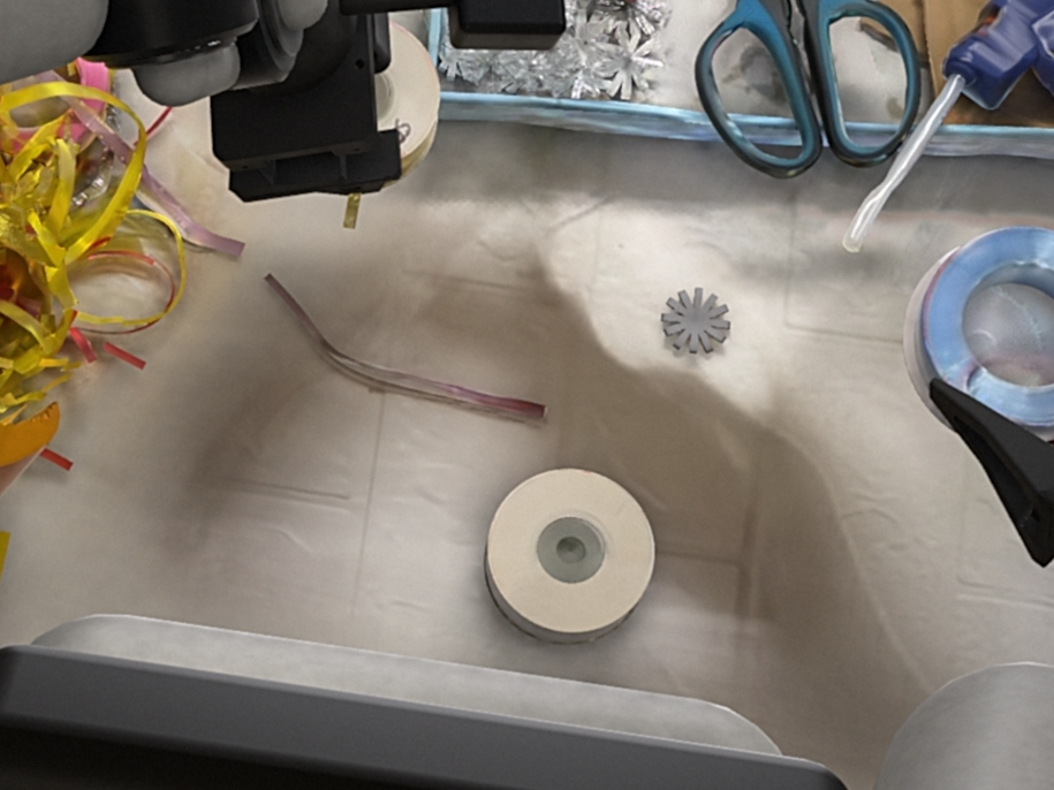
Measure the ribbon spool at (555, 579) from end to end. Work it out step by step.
Physical size ≈ 7.3 cm
Edge pixels: (528, 635), (607, 478)
Apparent size = √((607 − 528)² + (635 − 478)²) = 176 px
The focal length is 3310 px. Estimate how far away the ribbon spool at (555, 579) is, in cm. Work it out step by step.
Depth = focal length × physical size / apparent size = 3310 × 7.3 / 176 = 137.3 cm
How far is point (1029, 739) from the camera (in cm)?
87.2
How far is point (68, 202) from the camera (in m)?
1.380
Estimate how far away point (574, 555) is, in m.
1.367
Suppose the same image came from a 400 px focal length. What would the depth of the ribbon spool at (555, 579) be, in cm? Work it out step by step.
Depth = focal length × physical size / apparent size = 400 × 7.3 / 176 = 16.6 cm
